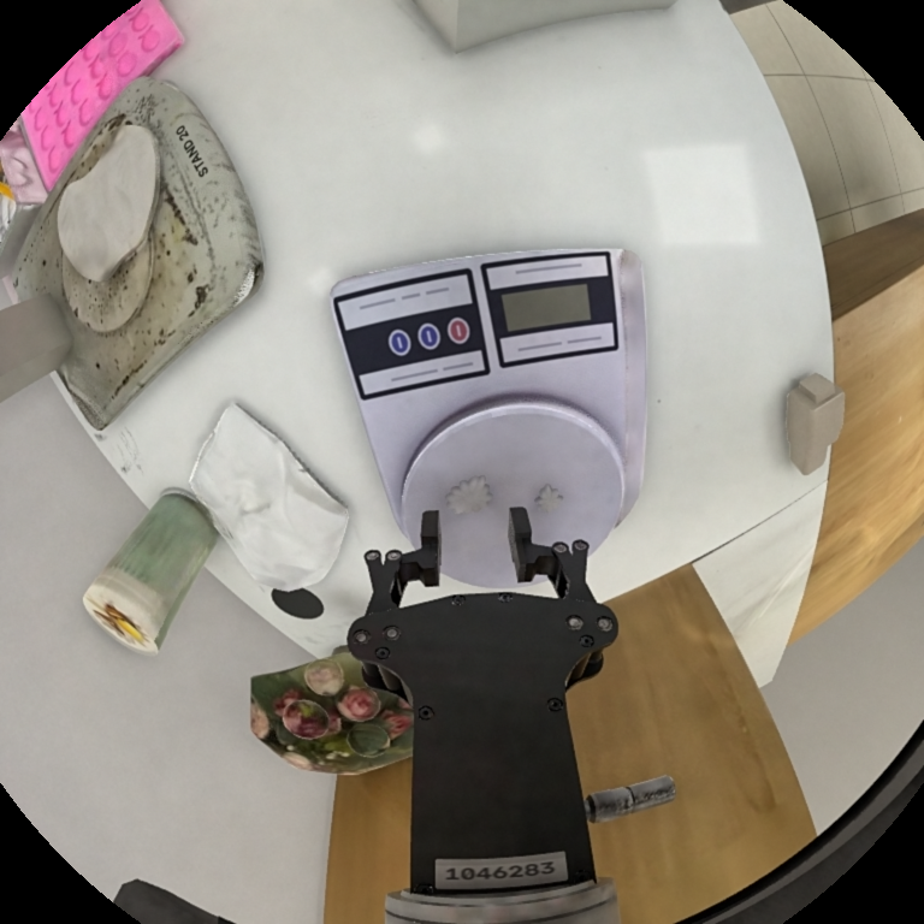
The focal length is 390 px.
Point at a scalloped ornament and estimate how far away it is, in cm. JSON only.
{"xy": [477, 489], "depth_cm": 21.5}
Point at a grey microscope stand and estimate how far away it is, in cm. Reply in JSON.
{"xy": [114, 371], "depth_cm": 18.6}
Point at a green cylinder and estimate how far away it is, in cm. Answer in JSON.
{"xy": [122, 605], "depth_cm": 16.4}
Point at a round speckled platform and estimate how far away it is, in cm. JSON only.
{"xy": [128, 295], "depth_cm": 15.9}
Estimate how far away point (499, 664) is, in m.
0.105
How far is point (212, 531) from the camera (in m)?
0.269
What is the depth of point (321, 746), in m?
0.228
